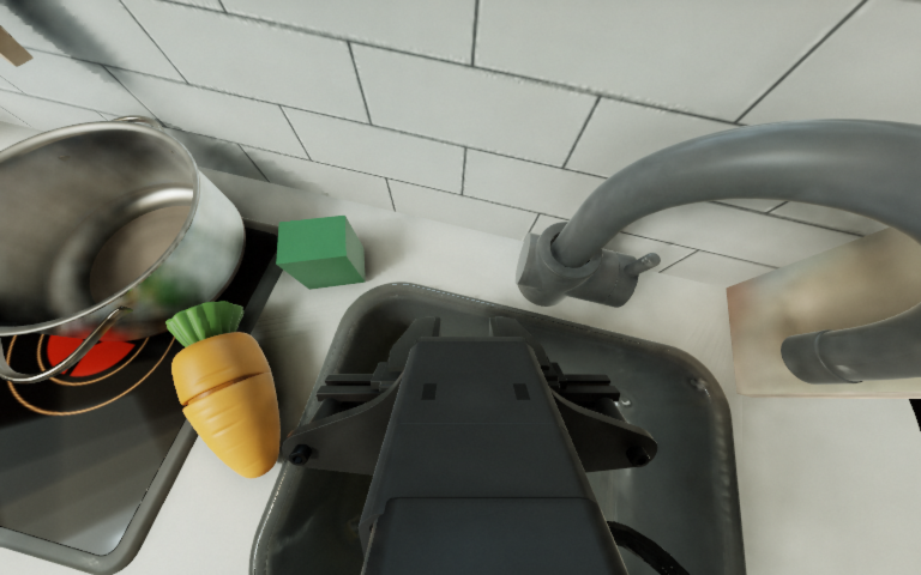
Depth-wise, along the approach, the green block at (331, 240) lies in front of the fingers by 0.04 m.
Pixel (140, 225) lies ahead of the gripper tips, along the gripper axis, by 0.08 m.
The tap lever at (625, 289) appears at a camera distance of 0.16 m.
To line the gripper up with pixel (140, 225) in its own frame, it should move 0.22 m left and 0.04 m up.
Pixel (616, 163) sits 0.13 m from the camera.
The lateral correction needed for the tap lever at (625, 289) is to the right.
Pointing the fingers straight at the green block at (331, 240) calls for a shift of 0.07 m left and 0.04 m up.
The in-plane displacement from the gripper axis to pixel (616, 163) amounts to 0.07 m right and 0.08 m up.
